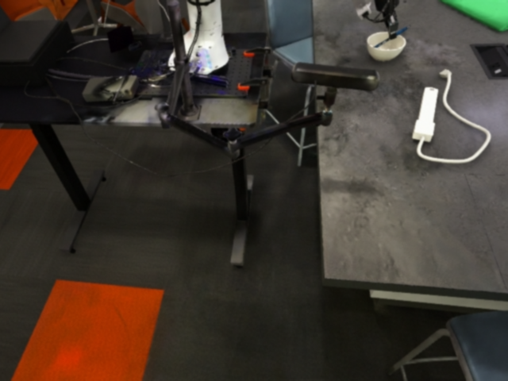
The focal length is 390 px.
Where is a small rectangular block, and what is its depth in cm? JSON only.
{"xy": [96, 94], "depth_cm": 139.7}
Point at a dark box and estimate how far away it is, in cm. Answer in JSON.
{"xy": [4, 78], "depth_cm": 153.5}
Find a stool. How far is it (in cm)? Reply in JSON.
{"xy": [486, 355], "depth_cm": 107.9}
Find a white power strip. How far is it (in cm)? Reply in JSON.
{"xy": [426, 104], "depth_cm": 121.2}
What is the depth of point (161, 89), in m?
1.416
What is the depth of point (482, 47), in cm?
143.4
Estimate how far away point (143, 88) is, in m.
1.432
